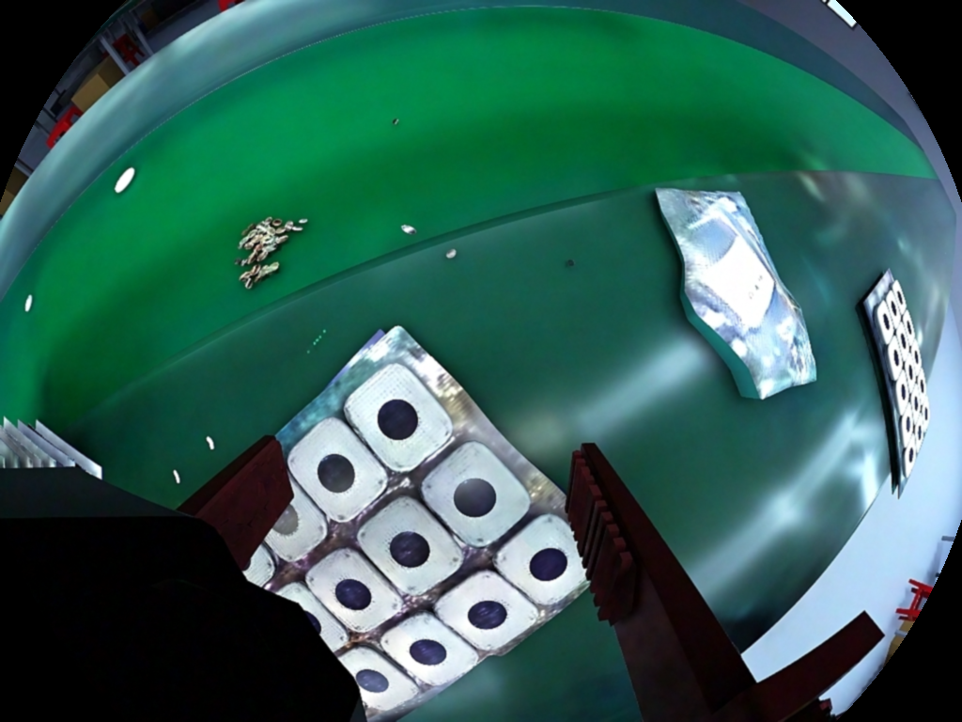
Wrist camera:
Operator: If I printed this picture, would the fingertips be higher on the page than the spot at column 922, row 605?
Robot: Yes.
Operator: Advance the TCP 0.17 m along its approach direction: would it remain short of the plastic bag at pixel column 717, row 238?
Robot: no
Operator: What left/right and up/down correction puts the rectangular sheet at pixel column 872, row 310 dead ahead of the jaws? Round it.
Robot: It needs 0.42 m to the right and 0.06 m up.
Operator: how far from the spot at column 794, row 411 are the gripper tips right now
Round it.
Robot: About 0.25 m.
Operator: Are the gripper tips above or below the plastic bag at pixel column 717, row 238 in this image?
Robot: The gripper tips appear below the plastic bag at pixel column 717, row 238 in the image.
